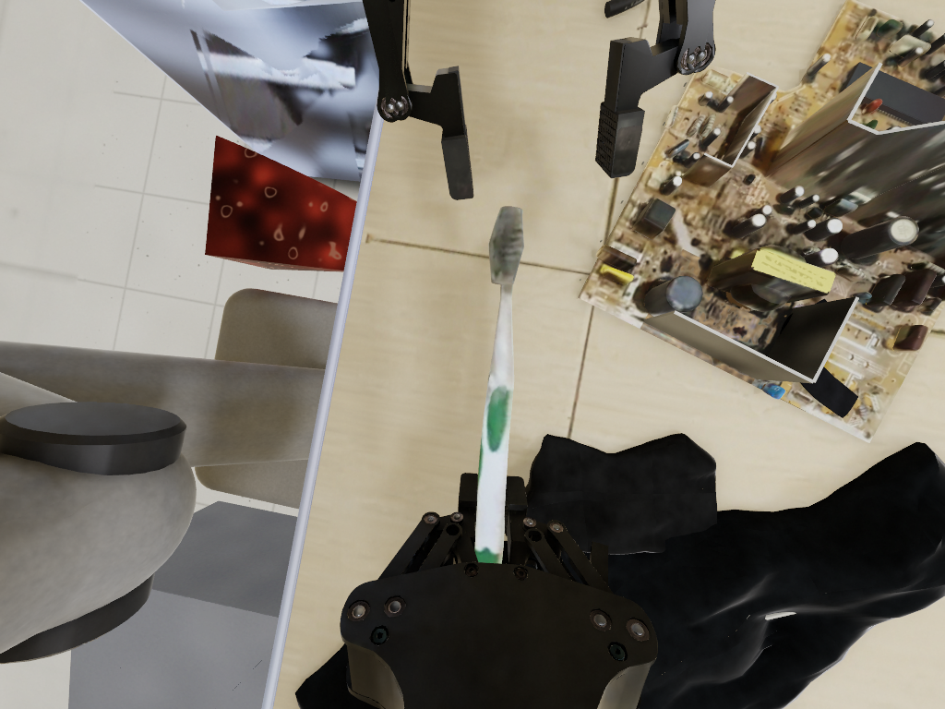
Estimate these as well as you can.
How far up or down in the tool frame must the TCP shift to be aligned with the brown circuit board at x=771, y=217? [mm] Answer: You'd move 119 millimeters up.
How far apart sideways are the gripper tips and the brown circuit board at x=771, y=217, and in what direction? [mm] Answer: 184 millimeters to the right.
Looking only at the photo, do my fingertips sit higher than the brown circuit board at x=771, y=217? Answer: No.
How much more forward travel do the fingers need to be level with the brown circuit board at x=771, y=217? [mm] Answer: I'd say 126 millimeters.
